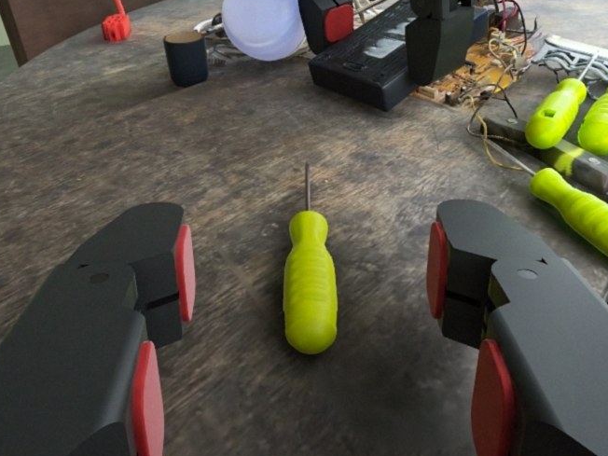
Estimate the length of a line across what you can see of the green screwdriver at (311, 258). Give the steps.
Physical span: about 2.1 cm
Endpoints: (287, 258), (331, 258)
Span in pixels = 331 - 287 = 44 px
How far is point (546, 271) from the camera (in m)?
0.161
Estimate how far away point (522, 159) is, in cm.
35.8
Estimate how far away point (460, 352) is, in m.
0.217
